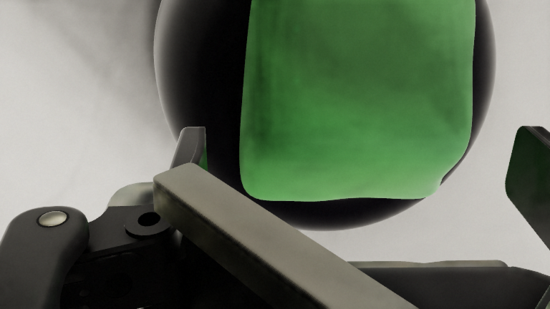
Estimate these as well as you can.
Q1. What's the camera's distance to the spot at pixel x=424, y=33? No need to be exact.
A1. 19cm

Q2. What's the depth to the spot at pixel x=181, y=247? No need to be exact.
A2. 12cm

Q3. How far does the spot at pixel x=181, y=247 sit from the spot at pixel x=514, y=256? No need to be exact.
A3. 30cm

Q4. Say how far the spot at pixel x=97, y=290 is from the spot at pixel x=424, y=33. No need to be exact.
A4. 14cm

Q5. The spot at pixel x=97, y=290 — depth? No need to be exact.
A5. 11cm

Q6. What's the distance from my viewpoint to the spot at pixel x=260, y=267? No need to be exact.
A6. 9cm

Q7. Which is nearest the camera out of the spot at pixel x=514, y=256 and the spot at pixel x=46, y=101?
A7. the spot at pixel x=46, y=101

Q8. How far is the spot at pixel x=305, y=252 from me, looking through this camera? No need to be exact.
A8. 9cm

